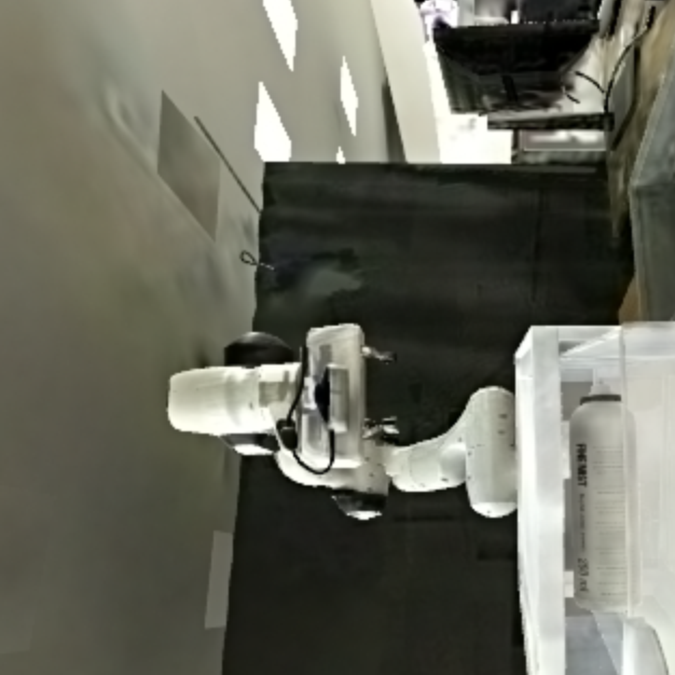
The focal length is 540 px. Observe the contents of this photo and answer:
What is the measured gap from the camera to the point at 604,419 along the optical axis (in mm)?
354

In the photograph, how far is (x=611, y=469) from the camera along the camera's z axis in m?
0.343

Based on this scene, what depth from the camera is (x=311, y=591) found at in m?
1.291

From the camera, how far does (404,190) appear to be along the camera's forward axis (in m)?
1.808

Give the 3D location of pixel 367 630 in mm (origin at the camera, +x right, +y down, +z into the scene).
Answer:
(71, 690, 1213)

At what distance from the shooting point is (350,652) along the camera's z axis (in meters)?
1.201

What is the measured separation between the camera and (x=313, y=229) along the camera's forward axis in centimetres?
177.7

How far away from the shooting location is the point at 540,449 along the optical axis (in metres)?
0.268

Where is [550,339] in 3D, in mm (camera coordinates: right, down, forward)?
(117, 1, 282)

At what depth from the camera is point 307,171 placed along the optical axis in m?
1.949

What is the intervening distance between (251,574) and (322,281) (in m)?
0.789

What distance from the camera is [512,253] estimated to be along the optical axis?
5.184ft

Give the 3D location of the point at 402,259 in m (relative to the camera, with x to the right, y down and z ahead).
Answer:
(0.217, -0.201, 1.658)
